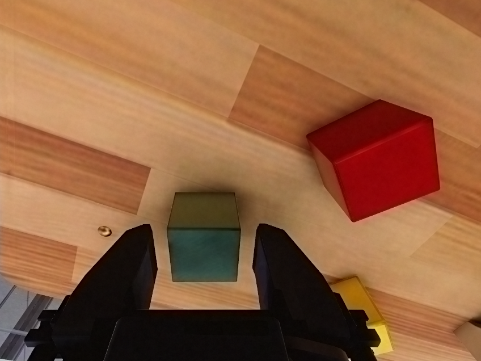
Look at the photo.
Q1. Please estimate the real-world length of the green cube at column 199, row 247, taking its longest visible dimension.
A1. Roughly 1.6 inches

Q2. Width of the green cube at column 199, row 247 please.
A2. Roughly 1.1 inches

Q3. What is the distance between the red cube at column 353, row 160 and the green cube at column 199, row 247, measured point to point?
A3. Roughly 2.5 inches

